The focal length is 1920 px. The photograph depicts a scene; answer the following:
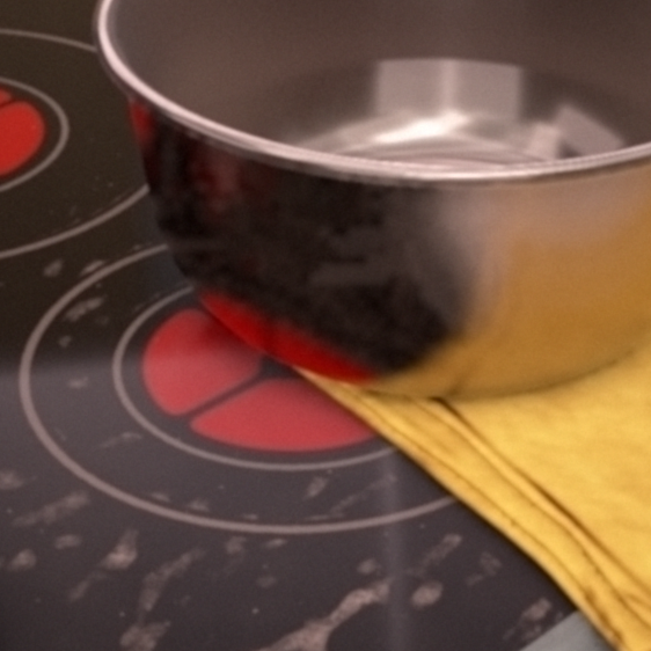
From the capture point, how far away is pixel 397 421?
0.313 meters

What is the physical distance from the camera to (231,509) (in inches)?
11.88

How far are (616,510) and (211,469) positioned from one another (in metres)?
0.066

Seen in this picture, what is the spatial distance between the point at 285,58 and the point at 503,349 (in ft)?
0.323

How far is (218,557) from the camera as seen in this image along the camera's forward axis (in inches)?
11.49

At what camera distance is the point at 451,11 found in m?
0.376

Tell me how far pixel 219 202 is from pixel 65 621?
0.222 feet

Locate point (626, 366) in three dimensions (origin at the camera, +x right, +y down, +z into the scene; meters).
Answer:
(0.051, 0.007, 0.323)

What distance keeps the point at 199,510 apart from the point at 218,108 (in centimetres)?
9.3

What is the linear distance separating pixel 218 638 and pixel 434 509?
44 millimetres

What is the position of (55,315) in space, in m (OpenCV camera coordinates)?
(-0.049, -0.002, 0.349)

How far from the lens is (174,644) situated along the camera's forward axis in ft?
0.904

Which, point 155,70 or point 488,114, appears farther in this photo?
point 488,114

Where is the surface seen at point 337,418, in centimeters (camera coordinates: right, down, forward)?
(0.2, 1.6, 32.2)

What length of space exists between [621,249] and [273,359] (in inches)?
2.85

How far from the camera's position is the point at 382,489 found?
306 mm

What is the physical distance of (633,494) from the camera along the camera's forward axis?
0.295m

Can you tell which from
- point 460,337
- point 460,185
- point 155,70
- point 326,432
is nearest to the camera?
point 460,185

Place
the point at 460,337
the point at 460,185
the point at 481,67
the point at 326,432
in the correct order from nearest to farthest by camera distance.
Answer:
1. the point at 460,185
2. the point at 460,337
3. the point at 326,432
4. the point at 481,67

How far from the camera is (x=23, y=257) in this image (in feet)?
1.201

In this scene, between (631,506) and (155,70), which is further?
(155,70)

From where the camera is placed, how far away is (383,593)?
0.935 feet

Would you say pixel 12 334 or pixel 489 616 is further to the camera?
pixel 12 334
